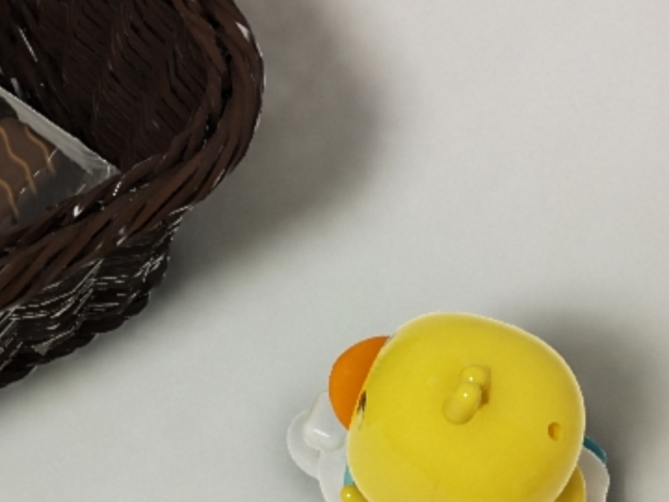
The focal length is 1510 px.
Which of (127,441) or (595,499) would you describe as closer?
(595,499)

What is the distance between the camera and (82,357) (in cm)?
45.3

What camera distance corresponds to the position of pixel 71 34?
450 mm

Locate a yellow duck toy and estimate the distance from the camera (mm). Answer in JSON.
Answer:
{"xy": [422, 435], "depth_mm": 321}

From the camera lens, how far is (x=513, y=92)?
479 millimetres

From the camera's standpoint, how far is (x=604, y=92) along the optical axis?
477mm

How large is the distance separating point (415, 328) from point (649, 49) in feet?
0.613

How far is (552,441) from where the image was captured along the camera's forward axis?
0.322 meters

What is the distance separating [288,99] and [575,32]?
0.310ft

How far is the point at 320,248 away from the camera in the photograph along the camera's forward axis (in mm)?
462

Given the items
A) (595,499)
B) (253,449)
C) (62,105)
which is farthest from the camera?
(62,105)

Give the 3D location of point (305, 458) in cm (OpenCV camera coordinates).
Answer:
(-0.8, 5.7, 41.7)

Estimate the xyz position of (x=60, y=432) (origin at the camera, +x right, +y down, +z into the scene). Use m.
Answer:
(-0.081, 0.053, 0.445)

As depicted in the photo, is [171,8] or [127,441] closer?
[171,8]

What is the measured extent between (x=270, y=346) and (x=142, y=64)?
94 mm

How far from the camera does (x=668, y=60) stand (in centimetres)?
48.0

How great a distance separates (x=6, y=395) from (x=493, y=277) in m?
0.150

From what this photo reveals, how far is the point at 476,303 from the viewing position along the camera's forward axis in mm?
453
